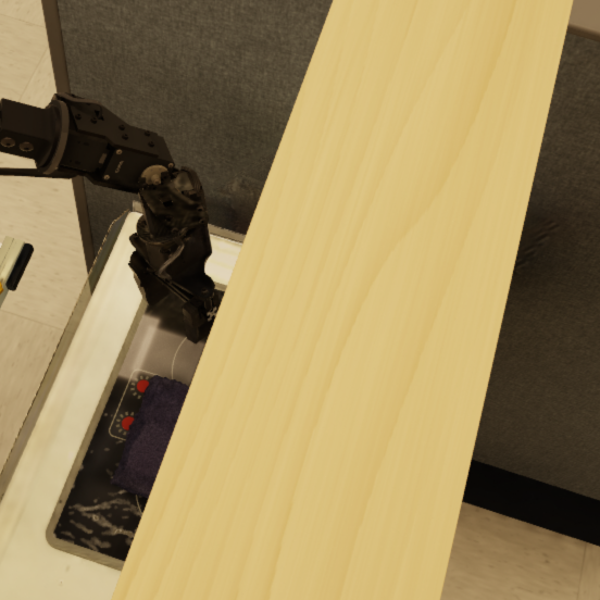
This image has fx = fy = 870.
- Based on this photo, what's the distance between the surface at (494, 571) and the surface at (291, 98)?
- 902 millimetres
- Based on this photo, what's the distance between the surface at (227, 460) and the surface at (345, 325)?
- 73 millimetres
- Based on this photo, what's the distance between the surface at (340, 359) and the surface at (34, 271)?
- 1303 millimetres
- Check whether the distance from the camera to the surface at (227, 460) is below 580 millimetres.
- yes
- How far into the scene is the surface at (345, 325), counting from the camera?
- 353 millimetres
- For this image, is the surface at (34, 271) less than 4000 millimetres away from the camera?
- yes
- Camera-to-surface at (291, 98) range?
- 868 millimetres
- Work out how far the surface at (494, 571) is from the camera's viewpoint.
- 1417 millimetres
